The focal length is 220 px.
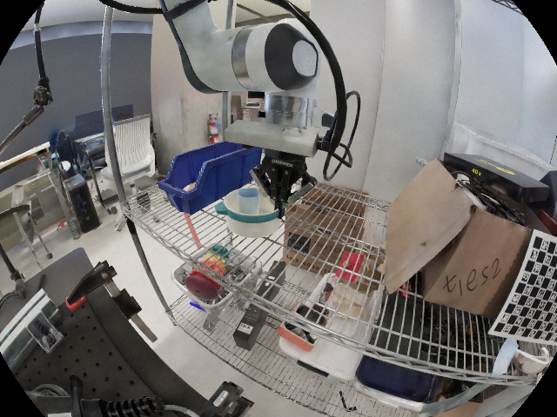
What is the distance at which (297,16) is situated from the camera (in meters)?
0.162

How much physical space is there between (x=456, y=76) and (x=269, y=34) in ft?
4.047

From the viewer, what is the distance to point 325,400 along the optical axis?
644mm

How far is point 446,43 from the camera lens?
2.202 feet

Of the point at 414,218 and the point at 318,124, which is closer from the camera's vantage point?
the point at 318,124

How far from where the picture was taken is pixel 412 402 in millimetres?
434

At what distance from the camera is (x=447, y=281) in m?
0.286

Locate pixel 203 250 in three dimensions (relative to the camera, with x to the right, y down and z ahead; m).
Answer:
(-0.393, 0.220, 1.066)

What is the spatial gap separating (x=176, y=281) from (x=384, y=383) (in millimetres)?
917

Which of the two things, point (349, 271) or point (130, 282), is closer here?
point (349, 271)

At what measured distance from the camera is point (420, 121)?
961 millimetres

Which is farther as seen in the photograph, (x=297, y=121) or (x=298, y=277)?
(x=298, y=277)

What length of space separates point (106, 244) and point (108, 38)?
1.597m

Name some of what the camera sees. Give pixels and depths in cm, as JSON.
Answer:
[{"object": "rainbow coloured toy", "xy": [198, 284], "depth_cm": 76.3}, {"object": "black box", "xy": [469, 165], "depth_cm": 33.6}]

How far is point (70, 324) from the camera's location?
17.4 centimetres

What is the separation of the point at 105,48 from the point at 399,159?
142.5 centimetres

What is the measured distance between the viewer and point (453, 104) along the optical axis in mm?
804

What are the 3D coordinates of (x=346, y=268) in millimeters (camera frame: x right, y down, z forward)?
(226, 197, 672)
